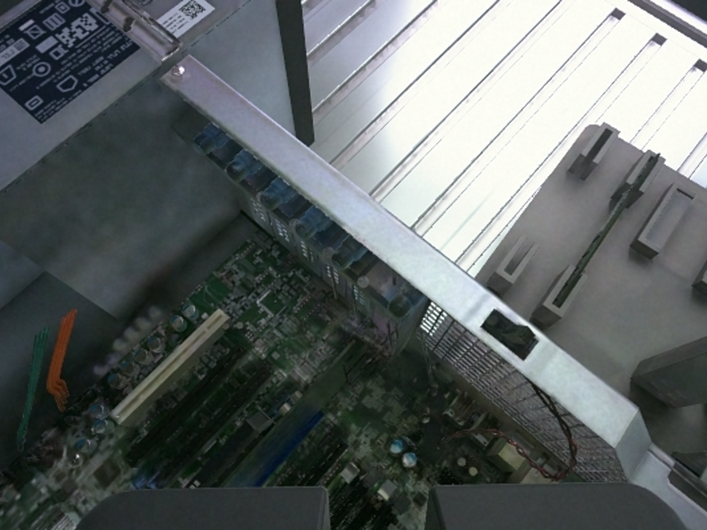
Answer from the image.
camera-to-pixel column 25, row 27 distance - 0.245 m.
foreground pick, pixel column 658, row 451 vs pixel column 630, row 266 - Pixel column 658, row 451.
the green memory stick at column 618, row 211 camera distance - 0.370 m.
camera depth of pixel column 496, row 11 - 0.485 m.
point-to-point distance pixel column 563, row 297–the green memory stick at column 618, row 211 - 0.076 m.
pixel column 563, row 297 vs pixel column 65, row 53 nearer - Pixel column 65, row 53.
